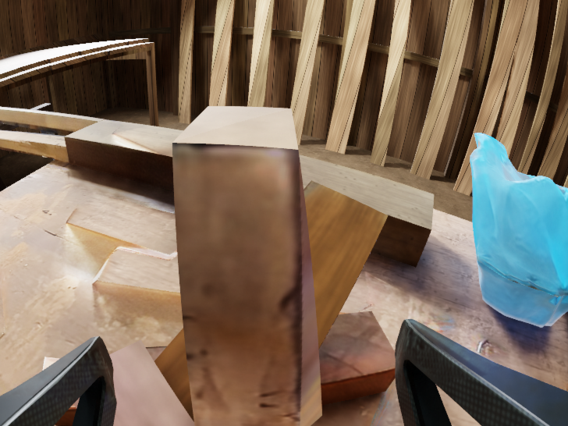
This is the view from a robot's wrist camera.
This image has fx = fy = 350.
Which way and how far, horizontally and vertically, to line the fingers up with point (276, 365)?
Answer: right by 1.1cm and down by 3.1cm
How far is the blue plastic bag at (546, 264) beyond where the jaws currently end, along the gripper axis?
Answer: 17.3cm
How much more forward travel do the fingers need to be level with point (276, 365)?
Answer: 2.2cm
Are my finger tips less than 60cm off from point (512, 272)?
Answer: yes
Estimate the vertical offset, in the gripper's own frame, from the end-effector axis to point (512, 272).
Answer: down by 9.3cm
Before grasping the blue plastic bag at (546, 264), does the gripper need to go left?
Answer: no
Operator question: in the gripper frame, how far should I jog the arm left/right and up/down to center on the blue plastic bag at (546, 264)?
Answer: right by 35.2cm and down by 8.3cm
